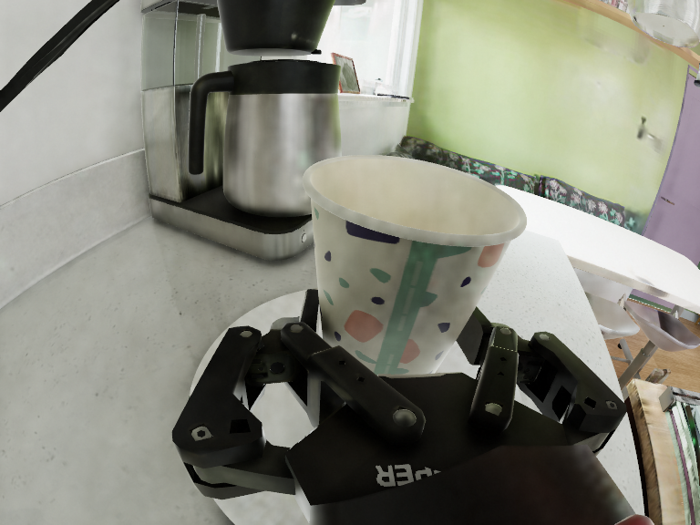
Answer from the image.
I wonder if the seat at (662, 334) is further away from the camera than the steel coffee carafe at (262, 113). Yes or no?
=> Yes
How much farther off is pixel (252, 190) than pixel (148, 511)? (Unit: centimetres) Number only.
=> 20.9
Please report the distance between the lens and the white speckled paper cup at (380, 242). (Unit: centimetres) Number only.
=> 8.8
